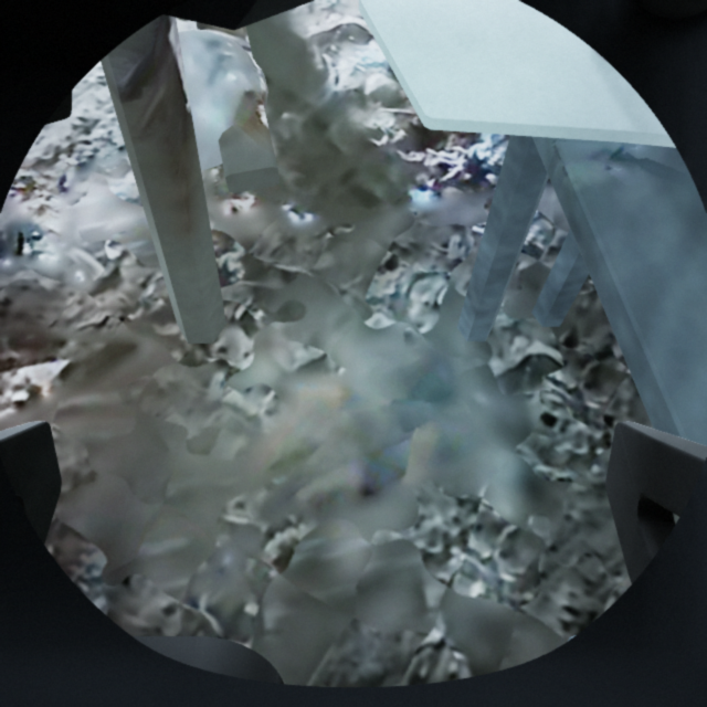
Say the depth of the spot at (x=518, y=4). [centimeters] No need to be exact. Approximately 55 cm.
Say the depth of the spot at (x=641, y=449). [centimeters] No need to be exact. Approximately 12 cm.
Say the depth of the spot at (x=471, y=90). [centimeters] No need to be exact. Approximately 52 cm.
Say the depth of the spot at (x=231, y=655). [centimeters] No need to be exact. Approximately 5 cm.
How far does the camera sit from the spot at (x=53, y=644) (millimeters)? I'd say 16 mm.
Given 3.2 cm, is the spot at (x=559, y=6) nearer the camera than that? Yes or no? Yes
